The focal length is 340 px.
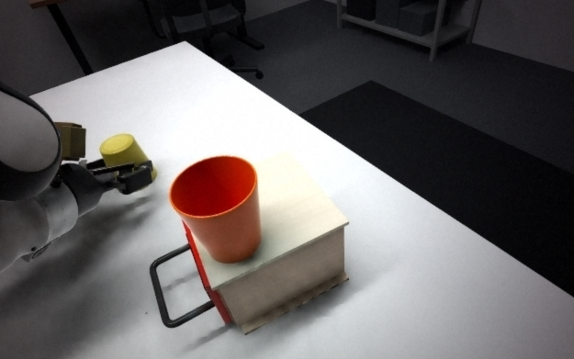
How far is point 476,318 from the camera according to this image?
0.380 metres

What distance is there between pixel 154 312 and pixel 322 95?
1969mm

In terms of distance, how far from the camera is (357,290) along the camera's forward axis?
0.421 m

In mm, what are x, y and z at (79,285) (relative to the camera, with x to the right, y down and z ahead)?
(-290, 148, 477)

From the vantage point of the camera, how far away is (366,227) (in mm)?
490

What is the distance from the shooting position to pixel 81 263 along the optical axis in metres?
0.505

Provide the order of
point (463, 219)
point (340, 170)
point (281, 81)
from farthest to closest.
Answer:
point (281, 81), point (463, 219), point (340, 170)

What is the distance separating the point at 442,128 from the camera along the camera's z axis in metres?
1.826

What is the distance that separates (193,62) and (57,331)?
2.549ft

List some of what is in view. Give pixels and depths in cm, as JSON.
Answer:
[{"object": "orange cup", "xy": [234, 212], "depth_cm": 27.5}]

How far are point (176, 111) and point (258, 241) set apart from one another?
1.848 feet

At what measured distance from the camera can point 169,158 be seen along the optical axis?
668 mm

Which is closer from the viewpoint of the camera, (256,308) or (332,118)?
(256,308)

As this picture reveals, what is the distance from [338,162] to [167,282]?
335mm

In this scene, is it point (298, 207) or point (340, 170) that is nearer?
point (298, 207)

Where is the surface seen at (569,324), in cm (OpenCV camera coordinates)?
(30.4, 15.6, 36.4)

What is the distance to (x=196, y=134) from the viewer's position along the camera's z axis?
71.8 centimetres

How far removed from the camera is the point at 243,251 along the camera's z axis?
0.320 meters
